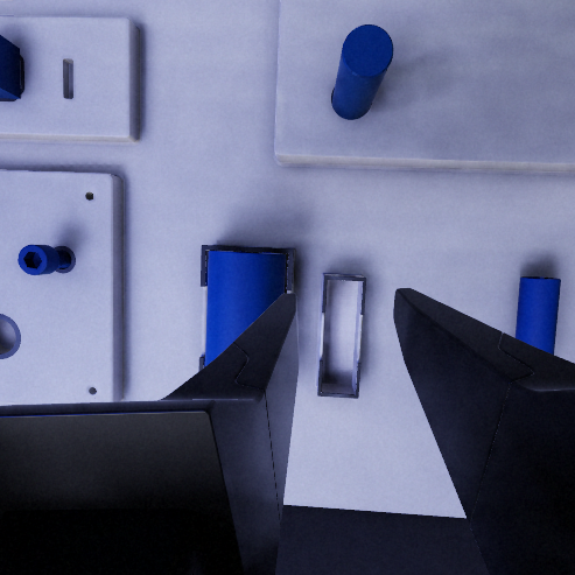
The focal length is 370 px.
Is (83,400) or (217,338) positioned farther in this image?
(83,400)

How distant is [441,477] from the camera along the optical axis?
0.591 feet

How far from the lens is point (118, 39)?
0.158 meters

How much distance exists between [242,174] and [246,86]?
0.126ft

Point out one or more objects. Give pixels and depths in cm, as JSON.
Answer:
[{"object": "blue small bolt", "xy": [29, 264], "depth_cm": 15.2}]

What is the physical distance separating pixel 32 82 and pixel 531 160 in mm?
215

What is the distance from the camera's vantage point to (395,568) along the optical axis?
0.193 m

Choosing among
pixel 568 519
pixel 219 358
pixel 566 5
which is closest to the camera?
pixel 568 519

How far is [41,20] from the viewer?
15.8 cm

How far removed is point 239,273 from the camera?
14.1 centimetres

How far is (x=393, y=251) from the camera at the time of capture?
0.170 m

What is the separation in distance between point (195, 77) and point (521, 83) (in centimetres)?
13.7

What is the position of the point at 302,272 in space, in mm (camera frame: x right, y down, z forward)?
(7, -7, 173)

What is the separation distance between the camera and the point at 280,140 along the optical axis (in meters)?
0.154

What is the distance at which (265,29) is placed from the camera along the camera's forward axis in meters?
0.163

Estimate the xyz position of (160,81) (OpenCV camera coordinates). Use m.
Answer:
(-0.058, -0.094, 0.167)

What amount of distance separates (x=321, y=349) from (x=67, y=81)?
0.540 feet

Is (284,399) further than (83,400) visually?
No
